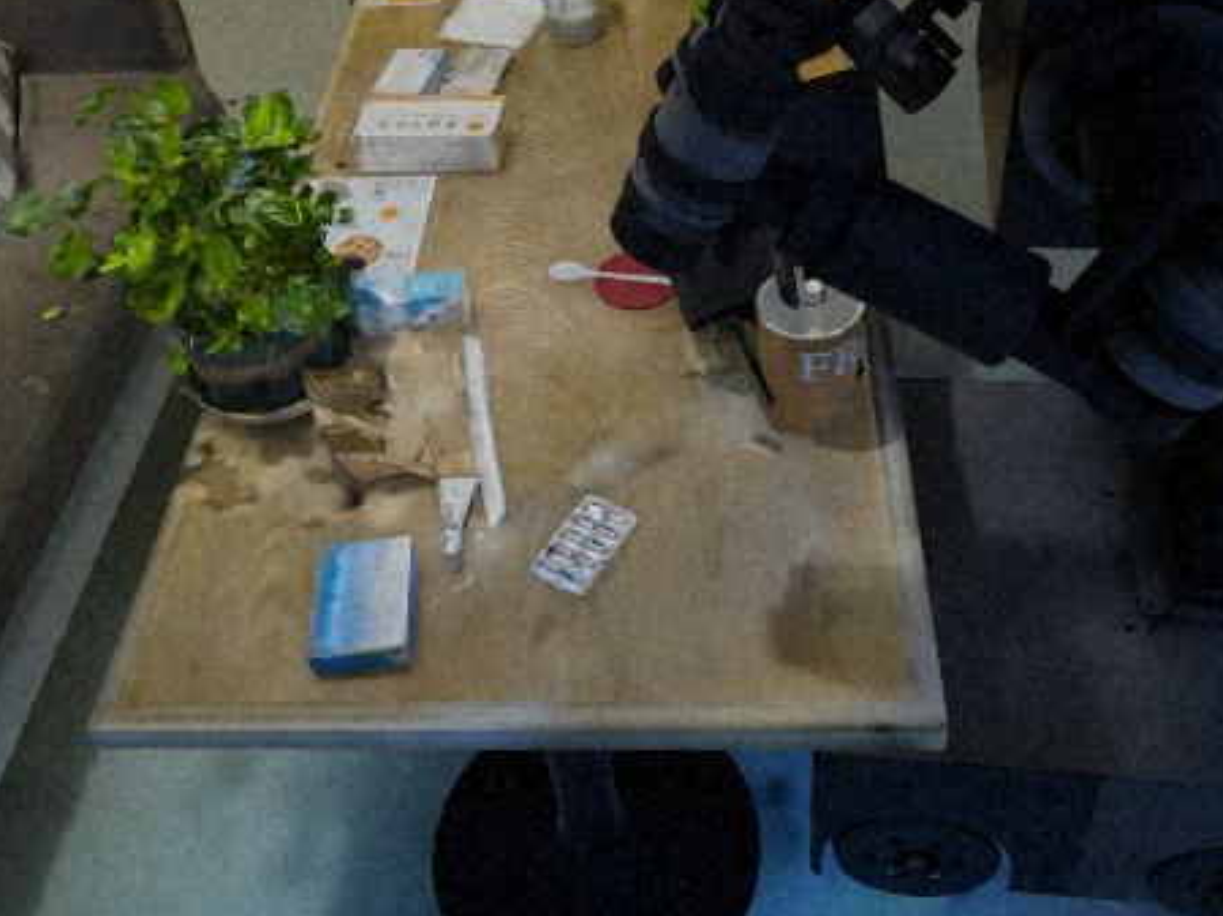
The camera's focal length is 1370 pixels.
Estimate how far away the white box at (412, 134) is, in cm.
147.9
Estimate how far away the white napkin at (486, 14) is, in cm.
181.6
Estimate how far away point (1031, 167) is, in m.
1.018
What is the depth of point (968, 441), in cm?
167.2
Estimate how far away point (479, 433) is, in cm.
121.2
